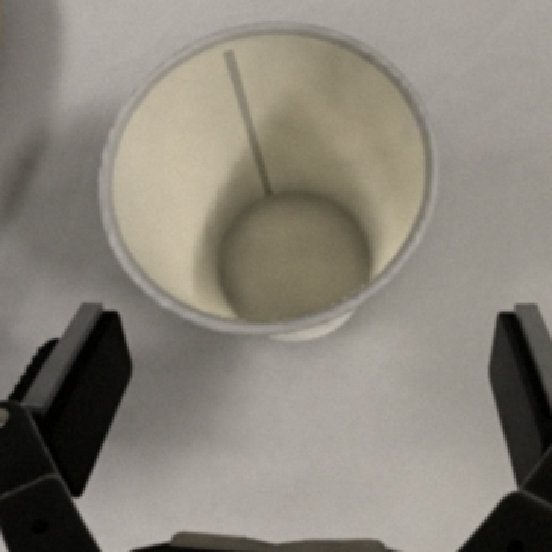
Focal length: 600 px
- Figure out the depth difference between the white cup at (334,194) and the closer spot at (249,548)
Round it.
- about 14 cm
- Figure out the depth difference between the spot at (109,238) and the closer spot at (34,399)
Round it.
- about 3 cm
- Figure out the depth difference between the spot at (372,217) and the closer spot at (393,163)
Round it.
- about 4 cm
- Figure out the depth difference between the spot at (75,385) and the closer spot at (55,493)
Round it.
- about 3 cm
- Distance from the spot at (34,399) to the white cup at (334,194)? Round it.
- about 14 cm
